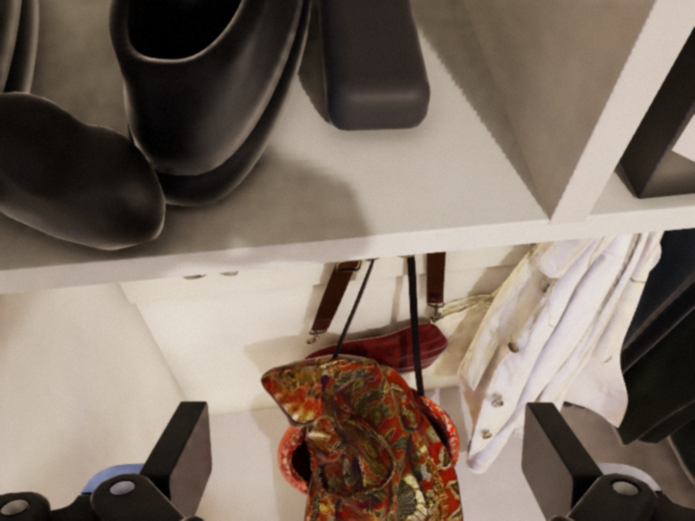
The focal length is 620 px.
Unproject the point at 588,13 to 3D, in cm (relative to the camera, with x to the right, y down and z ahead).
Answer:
(9.3, -9.5, 23.7)

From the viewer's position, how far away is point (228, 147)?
27.7 cm

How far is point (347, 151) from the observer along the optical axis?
312mm

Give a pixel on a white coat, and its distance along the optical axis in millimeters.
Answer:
[587,317], 758 millimeters

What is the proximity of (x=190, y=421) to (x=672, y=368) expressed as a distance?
38.36 inches

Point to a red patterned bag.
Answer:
(427, 407)

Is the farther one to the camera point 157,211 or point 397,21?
point 397,21

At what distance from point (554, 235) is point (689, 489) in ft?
3.75

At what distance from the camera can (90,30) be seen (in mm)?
361

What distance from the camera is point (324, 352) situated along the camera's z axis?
996 mm

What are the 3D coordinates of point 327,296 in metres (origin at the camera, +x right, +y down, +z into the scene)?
(-0.028, 0.048, 0.836)

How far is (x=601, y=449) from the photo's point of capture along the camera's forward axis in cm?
123.1

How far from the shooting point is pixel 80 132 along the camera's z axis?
25.3cm

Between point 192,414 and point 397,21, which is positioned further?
point 397,21

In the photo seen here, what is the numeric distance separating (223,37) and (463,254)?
0.64 metres

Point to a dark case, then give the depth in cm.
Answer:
(389,82), 29.7 cm

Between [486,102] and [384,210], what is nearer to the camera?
[384,210]

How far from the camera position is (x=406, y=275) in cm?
90.2

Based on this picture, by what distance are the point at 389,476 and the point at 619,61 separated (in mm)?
806

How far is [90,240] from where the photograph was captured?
0.850ft
